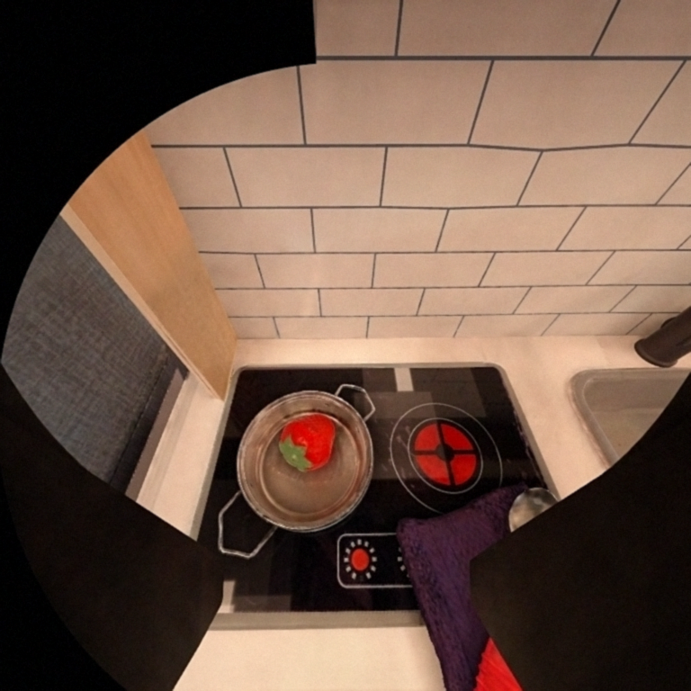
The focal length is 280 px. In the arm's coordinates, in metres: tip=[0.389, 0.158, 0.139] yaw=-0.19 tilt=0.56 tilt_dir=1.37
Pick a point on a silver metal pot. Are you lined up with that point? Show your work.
Silver metal pot: pixel (309, 506)
Spot straight below the gripper: (345, 568)
Offset right in the picture ≈ -0.028 m
Offset up in the picture ≈ 0.036 m
Picture right, in the arm's axes = (cos(yaw), sin(yaw)) = (cos(-0.19), sin(-0.19)) = (0.982, -0.189)
Picture up, in the arm's axes = (-sin(yaw), cos(yaw)) = (0.189, 0.982)
Move = offset right · picture right + offset up · picture up = -0.028 · (0.982, -0.189) + 0.036 · (0.189, 0.982) = (-0.021, 0.041) m
Target = tip + move = (0.389, 0.158) + (-0.021, 0.041) = (0.368, 0.199) m
Distance to move = √((-0.021)² + 0.041²) = 0.046 m
Lined up (within 0.02 m)? 0.046 ≥ 0.02, so no
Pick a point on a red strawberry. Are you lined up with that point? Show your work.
Red strawberry: pixel (297, 443)
Spot straight below the gripper: (345, 568)
Offset right in the picture ≈ -0.035 m
Offset up in the picture ≈ 0.072 m
Picture right, in the arm's axes = (cos(yaw), sin(yaw)) = (cos(-0.19), sin(-0.19)) = (0.982, -0.189)
Picture up, in the arm's axes = (-sin(yaw), cos(yaw)) = (0.189, 0.982)
Move = offset right · picture right + offset up · picture up = -0.035 · (0.982, -0.189) + 0.072 · (0.189, 0.982) = (-0.021, 0.077) m
Target = tip + move = (0.389, 0.158) + (-0.021, 0.077) = (0.368, 0.235) m
Distance to move = √((-0.021)² + 0.077²) = 0.080 m
Lined up (within 0.02 m)? 0.080 ≥ 0.02, so no
